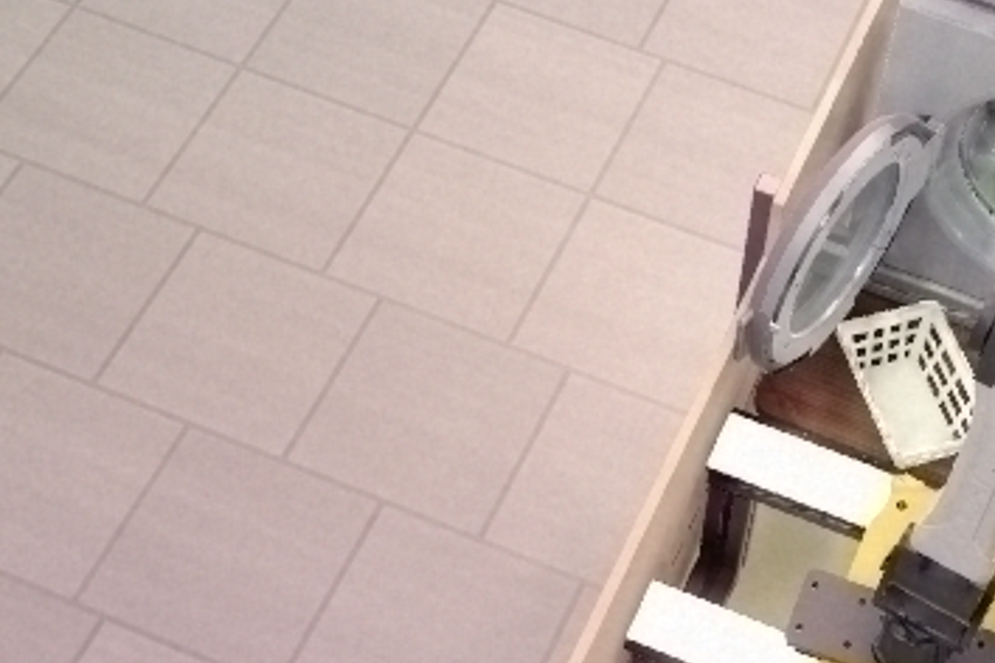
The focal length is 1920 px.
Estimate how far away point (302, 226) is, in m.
2.922
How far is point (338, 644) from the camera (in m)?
2.561
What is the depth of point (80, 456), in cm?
268.7
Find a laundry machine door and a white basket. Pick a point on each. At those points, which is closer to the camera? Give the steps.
Laundry machine door: at (791, 302), depth ~ 155.7 cm
White basket: at (898, 408), depth ~ 179.2 cm
Comparison: 155.7 < 179.2
Closer to the camera: laundry machine door
